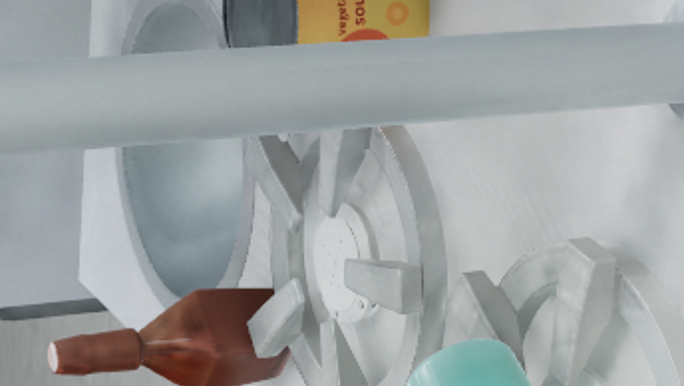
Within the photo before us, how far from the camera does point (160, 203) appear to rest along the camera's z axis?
42.97 inches

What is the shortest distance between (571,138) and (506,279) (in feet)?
0.187

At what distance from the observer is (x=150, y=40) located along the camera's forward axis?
3.504ft

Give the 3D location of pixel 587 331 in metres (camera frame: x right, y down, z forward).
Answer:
(0.077, 0.044, 0.705)

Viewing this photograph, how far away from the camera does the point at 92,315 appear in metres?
2.526

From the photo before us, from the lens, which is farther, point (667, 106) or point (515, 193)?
point (515, 193)

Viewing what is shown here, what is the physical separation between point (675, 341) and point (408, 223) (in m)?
0.161

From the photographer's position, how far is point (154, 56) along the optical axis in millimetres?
579

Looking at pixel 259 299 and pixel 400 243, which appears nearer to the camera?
pixel 400 243

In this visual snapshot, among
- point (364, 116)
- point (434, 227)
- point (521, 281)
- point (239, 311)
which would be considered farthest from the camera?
point (239, 311)

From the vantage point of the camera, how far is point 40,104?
1.829 feet

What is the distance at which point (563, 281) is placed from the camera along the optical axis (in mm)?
707

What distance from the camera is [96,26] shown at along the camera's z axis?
1.111m

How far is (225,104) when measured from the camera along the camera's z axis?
0.581m

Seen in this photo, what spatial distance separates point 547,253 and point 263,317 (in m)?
0.198

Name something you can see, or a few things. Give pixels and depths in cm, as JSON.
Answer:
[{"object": "reddish-brown bottle", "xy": [195, 351], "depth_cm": 91.4}]

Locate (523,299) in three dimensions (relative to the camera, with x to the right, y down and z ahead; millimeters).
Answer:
(62, 36, 756)

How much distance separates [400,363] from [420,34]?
123mm
